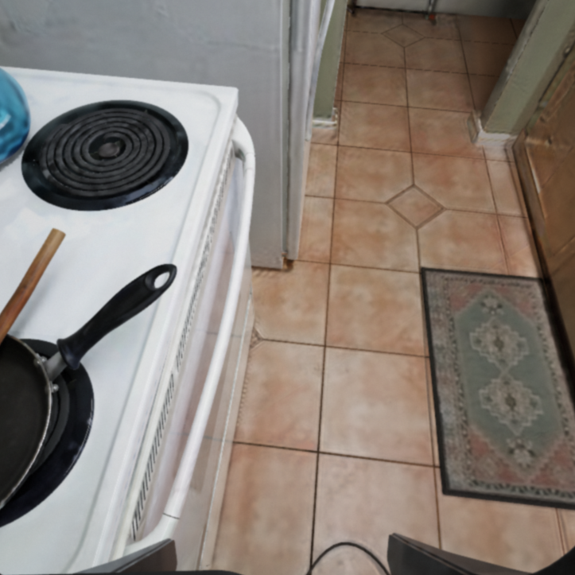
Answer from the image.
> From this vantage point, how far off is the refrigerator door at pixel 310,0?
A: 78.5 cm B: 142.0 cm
A
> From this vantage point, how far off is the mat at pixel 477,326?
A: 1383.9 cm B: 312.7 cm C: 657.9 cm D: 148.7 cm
D
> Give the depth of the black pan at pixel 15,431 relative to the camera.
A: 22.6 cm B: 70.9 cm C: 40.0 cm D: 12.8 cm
C
